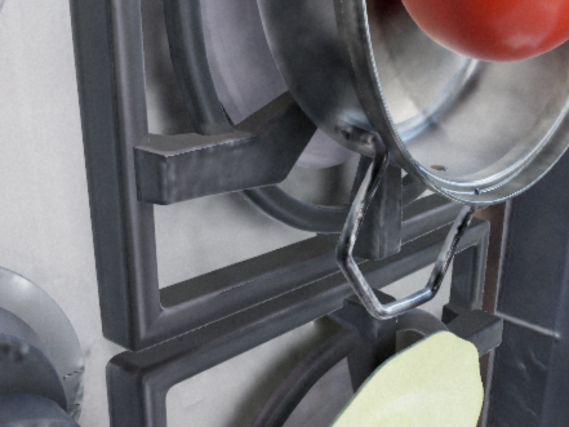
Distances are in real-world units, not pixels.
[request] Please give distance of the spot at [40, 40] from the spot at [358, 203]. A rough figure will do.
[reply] The distance is about 0.06m.
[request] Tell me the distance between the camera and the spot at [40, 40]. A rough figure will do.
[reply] The camera is 0.12m from the spot at [40, 40].
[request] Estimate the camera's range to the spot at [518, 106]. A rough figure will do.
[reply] I'd say 0.16m.
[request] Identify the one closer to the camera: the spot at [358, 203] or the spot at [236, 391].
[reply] It looks like the spot at [358, 203] is nearer.
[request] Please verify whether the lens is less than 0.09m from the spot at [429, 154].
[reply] no
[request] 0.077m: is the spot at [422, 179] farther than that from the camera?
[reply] yes
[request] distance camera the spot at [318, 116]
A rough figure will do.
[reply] Roughly 0.13m.
